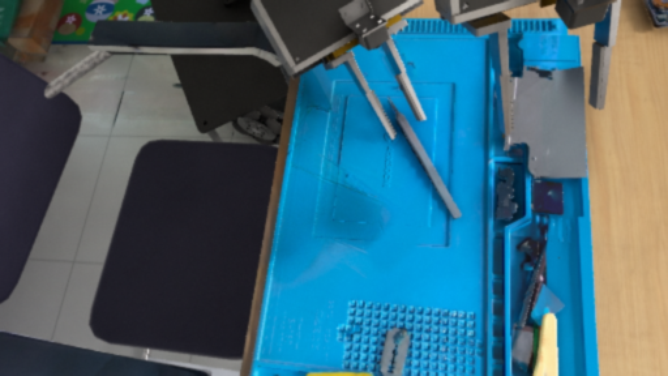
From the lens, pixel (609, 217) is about 18.4 in away.
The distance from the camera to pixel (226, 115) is 41.7 in.
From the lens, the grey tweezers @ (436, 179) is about 19.6 in away.
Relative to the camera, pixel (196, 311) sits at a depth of 30.9 in.
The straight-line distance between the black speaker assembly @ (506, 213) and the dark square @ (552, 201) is 1.7 in.
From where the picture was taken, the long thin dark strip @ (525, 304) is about 17.3 in away.
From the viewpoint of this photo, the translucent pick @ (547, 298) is 17.3 in away.
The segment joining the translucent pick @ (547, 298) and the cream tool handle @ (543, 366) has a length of 2.4 in.
